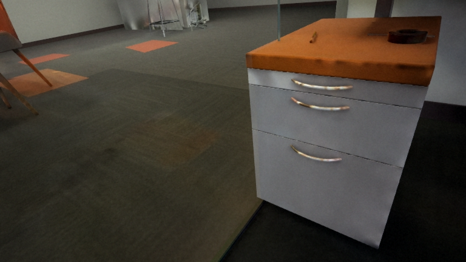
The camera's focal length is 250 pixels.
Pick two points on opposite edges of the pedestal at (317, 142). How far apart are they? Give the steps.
Real size: about 68.9 cm
Edges: (295, 213), (356, 18)
Size in the image = sqrt((356 - 295)^2 + (213 - 18)^2) = 204 px
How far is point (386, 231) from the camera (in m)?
0.775
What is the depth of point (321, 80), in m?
0.562
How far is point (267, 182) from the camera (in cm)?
83.4
